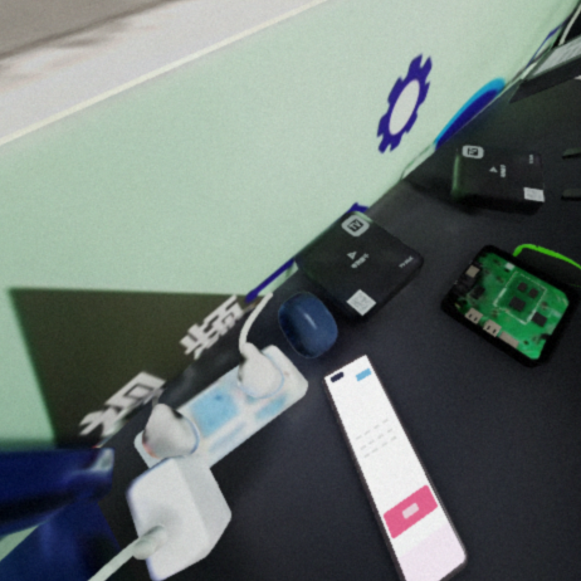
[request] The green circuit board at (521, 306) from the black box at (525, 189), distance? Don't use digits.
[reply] six inches
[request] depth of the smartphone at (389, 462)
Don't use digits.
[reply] ten inches
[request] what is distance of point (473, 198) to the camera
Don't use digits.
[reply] fourteen inches
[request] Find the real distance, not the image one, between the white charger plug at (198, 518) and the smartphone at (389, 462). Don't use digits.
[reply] six inches
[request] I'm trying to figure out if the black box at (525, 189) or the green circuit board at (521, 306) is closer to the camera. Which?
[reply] the green circuit board
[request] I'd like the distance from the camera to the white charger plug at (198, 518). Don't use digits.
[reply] six inches
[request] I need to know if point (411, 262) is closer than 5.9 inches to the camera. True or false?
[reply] false
